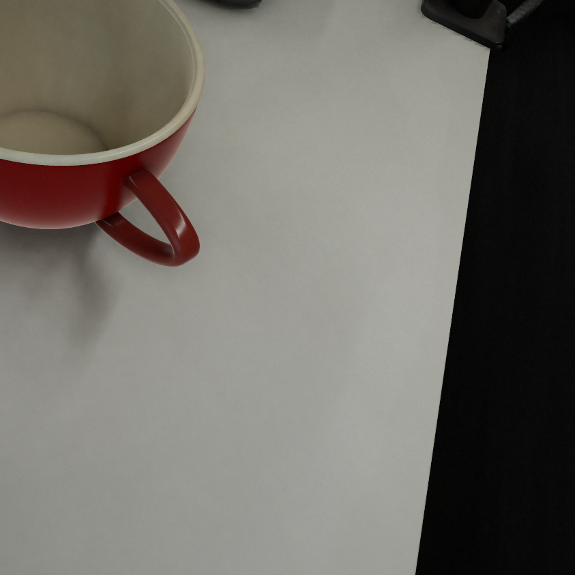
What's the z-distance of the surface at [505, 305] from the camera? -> 51.7 inches
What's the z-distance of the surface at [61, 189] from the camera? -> 6.9 inches
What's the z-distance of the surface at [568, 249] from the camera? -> 57.8 inches
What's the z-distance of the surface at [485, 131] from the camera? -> 63.0 inches
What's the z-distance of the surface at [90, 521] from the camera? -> 7.1 inches
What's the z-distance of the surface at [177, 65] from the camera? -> 8.5 inches
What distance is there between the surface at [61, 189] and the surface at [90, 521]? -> 3.7 inches
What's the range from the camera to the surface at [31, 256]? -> 8.6 inches
